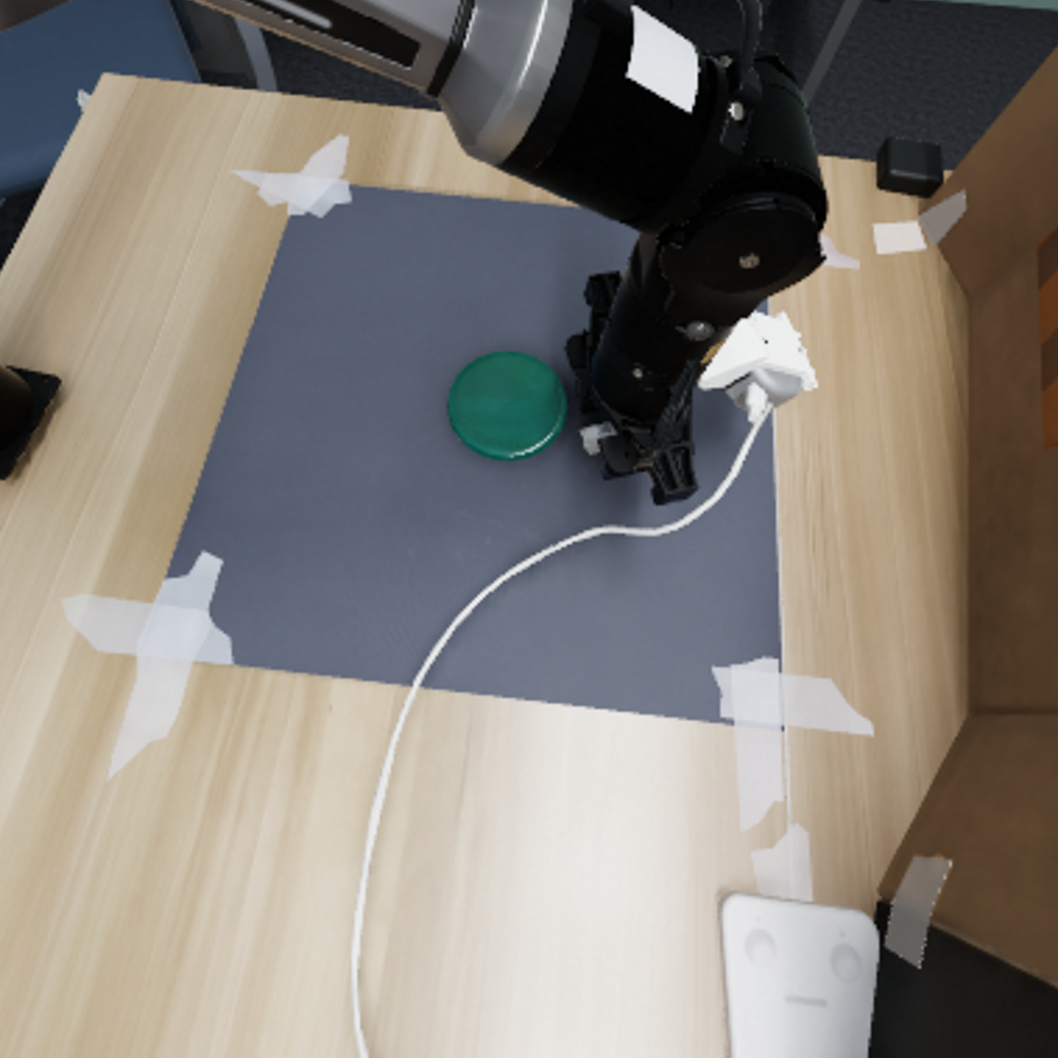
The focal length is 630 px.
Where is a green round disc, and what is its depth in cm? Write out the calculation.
Pixel: (501, 397)
Endpoints: (446, 406), (566, 406)
Apparent span = 566 − 446 = 120 px
Actual span ≈ 8.7 cm
Distance = focal length × actual span / apparent span = 630 × 8.7 / 120 = 45.7 cm
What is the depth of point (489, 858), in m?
0.36
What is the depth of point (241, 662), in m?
0.40
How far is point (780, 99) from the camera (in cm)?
21.0
